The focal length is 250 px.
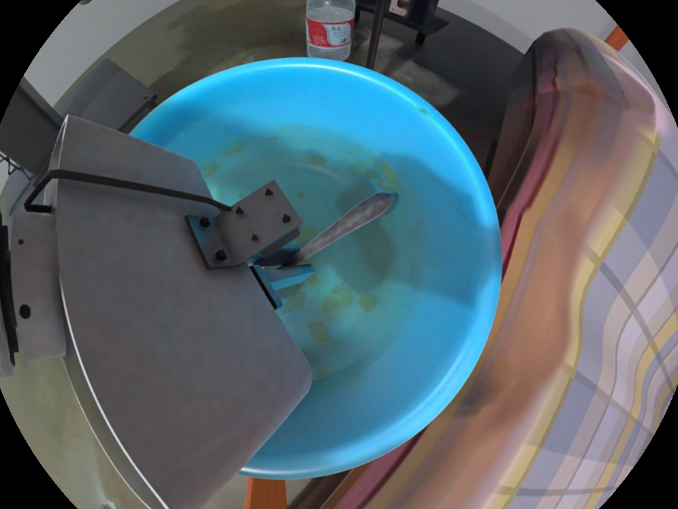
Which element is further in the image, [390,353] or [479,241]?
[390,353]

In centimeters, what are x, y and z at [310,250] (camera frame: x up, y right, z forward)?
(0.3, -2.4, 20.9)

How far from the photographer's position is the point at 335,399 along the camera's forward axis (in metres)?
0.18

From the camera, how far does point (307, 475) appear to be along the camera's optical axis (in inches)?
4.55

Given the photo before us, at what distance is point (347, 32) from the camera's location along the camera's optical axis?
61.2cm

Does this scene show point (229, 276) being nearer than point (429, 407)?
Yes

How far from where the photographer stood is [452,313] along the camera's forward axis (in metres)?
0.17

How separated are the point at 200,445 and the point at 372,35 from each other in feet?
2.47

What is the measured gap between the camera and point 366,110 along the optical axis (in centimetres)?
22.8

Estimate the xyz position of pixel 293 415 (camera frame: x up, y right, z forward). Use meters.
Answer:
(-0.127, -0.036, 0.167)

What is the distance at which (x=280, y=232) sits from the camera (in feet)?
0.35

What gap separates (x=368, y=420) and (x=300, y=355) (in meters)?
0.09

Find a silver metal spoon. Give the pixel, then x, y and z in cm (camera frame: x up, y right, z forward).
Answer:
(359, 214), at (3.5, 1.7, 21.6)

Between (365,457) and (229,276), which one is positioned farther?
(365,457)

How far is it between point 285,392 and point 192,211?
0.288ft

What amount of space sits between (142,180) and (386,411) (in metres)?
0.19

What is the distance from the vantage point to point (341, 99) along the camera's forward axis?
0.23 m

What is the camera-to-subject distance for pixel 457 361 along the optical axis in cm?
14.3
